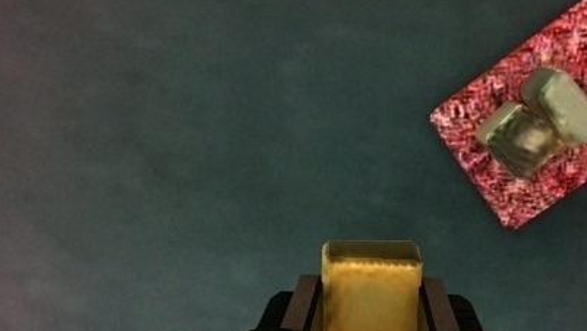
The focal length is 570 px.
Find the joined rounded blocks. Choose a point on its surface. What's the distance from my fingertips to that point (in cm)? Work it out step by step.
Where the fingertips would meet: at (370, 319), depth ≈ 15.4 cm
Joined rounded blocks: at (552, 120), depth ≈ 18.5 cm
Ahead = object depth - fingertip depth = 18.5 - 15.4 = 3.1 cm
Right of the fingertips ≈ 6.0 cm
Down from the fingertips ≈ -5.8 cm
Total distance = √(ahead² + right² + down²) = √(3.1² + 6.0² + (-5.8)²) = 8.9 cm
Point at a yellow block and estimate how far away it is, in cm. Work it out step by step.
Pixel: (381, 308)
Opposite edges: (323, 315), (417, 316)
Size in pixels = √((417 - 323)² + (316 - 315)²) = 94 px
Actual size ≈ 2.4 cm
Depth = focal length · actual size / size in pixels = 570 · 2.4 / 94 = 14.6 cm
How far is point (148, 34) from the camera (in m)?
0.20
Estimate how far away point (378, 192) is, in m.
0.22
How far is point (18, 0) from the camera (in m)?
0.20
